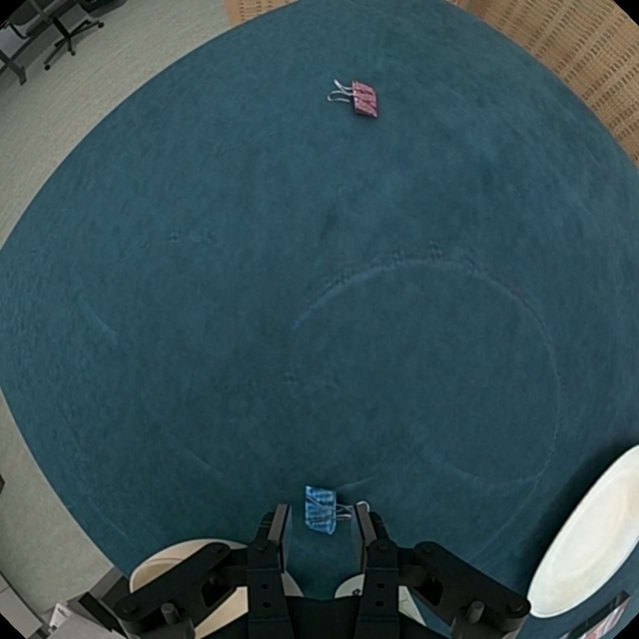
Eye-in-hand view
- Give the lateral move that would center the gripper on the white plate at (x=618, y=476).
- Right by 10.7 in
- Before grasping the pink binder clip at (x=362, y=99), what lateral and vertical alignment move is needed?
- Right by 1.2 in / up by 10.7 in
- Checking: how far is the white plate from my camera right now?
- 5.7 in
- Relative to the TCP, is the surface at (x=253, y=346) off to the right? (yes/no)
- No
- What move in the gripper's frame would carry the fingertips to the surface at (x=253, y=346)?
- Left by 1.6 in / up by 3.8 in / forward by 1.1 in
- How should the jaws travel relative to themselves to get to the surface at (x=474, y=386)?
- Right by 3.7 in / up by 2.8 in / forward by 1.0 in
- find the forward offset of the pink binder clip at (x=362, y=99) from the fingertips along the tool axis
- 0.6 in
